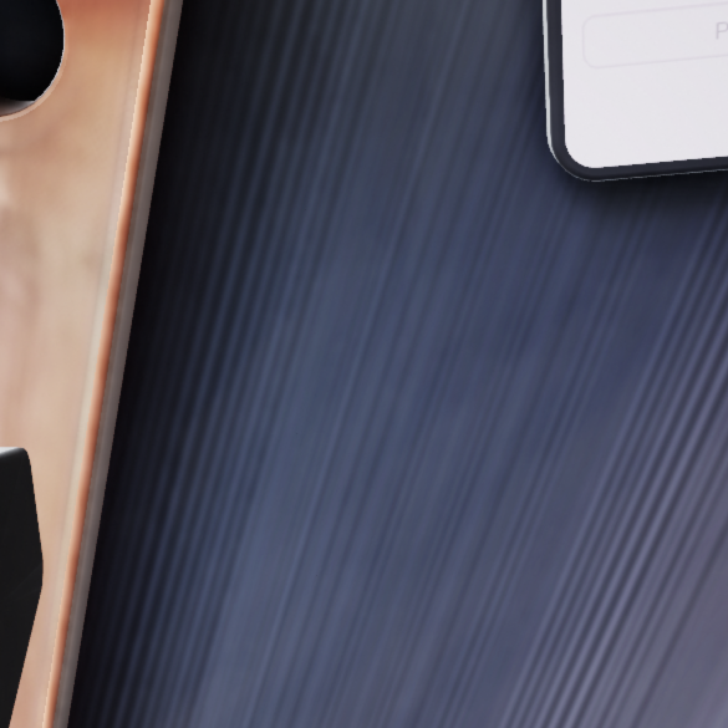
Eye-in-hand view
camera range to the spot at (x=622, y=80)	8 in
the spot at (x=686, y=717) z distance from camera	11 in
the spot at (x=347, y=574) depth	10 in
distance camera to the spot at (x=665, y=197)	9 in
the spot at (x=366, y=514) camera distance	10 in
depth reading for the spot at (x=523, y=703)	11 in
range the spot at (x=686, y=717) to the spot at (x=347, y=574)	4 in
